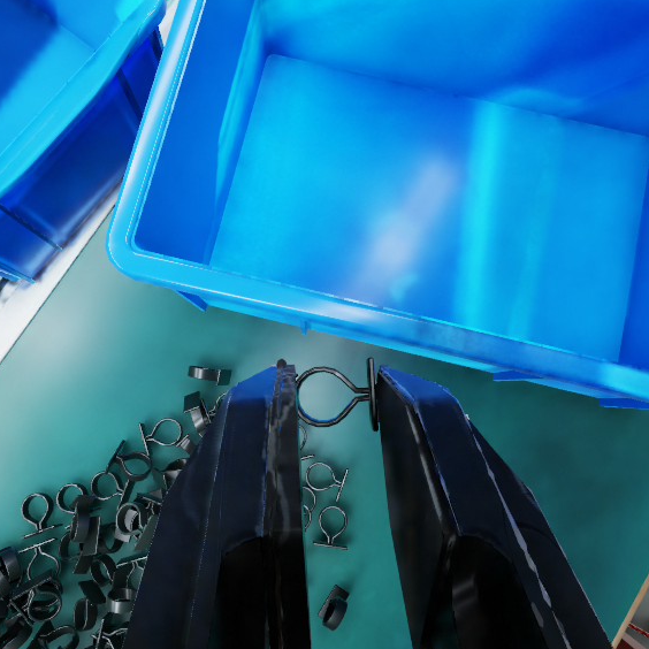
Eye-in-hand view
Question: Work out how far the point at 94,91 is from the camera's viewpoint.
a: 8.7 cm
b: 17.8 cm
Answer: b

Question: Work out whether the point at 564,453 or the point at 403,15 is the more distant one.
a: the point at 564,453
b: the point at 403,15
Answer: a

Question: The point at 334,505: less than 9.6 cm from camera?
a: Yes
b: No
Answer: b

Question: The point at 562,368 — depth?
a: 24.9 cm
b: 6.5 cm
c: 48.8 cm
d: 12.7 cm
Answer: d

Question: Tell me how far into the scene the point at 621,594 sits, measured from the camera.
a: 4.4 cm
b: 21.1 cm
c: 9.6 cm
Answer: b

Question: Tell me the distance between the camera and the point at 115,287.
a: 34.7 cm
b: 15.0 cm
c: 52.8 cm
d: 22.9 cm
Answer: d

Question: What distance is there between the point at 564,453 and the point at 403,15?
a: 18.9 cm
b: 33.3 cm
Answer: a

